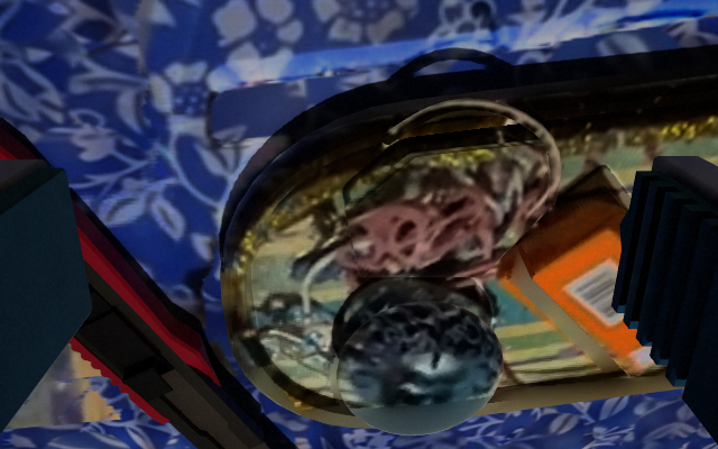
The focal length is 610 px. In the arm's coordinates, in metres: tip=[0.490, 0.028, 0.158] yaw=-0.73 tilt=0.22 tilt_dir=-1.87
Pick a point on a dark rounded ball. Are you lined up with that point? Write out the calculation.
Dark rounded ball: pixel (425, 376)
Spot straight below the gripper: (318, 35)
Gap right in the image ≈ 0.027 m
Gap up in the image ≈ -0.092 m
Image right, in the arm's axes = (cos(yaw), sin(yaw)) = (cos(-0.73), sin(-0.73)) = (0.745, -0.667)
Image up, in the arm's axes = (-sin(yaw), cos(yaw)) = (0.667, 0.745)
Move = gap right × image right + gap up × image up = 0.027 × (0.745, -0.667) + (-0.092) × (0.667, 0.745) = (-0.041, -0.087) m
Target = tip + move = (0.490, 0.028) + (-0.041, -0.087) = (0.449, -0.059) m
Length of the move = √((-0.041)² + (-0.087)²) = 0.096 m
Lined up (within 0.02 m)? 0.096 ≥ 0.02, so no
